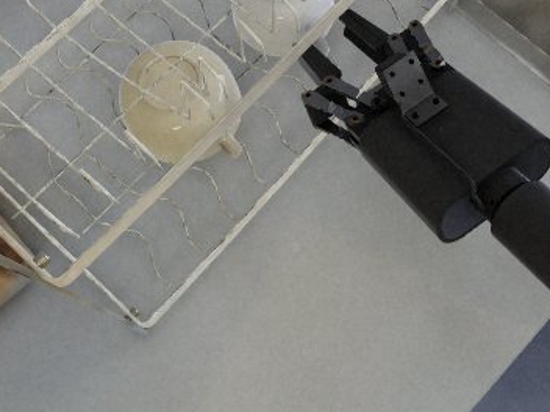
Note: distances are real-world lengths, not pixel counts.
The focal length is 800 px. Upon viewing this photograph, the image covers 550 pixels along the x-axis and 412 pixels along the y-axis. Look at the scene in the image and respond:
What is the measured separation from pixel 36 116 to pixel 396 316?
368mm

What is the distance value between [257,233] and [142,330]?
0.403ft

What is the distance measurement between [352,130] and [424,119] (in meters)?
0.055

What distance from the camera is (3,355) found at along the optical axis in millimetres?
687

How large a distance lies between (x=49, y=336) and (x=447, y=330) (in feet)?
1.080

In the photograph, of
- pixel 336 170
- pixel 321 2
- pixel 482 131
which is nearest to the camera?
pixel 482 131

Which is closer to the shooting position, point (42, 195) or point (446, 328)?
point (446, 328)

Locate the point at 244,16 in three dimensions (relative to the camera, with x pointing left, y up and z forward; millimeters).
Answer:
(25, 157, 656)

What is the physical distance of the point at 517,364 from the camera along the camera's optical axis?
4.695ft

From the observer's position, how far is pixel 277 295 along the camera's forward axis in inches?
26.89

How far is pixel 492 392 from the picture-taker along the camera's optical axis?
1422 mm

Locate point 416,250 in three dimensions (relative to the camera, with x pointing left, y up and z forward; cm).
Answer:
(-12.2, -3.8, 68.4)

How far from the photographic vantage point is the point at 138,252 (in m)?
0.701

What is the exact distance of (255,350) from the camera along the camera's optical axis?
67.3cm

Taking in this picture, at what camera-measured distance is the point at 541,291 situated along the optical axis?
668mm

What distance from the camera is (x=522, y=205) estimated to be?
0.472 metres

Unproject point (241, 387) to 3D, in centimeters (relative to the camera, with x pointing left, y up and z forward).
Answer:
(2.6, -14.6, 66.6)

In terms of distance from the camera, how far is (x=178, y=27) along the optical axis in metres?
0.756

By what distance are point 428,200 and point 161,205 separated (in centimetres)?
28.6

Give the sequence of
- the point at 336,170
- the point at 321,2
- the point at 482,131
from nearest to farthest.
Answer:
1. the point at 482,131
2. the point at 321,2
3. the point at 336,170

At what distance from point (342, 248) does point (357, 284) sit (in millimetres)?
33

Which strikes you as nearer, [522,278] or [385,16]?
[522,278]
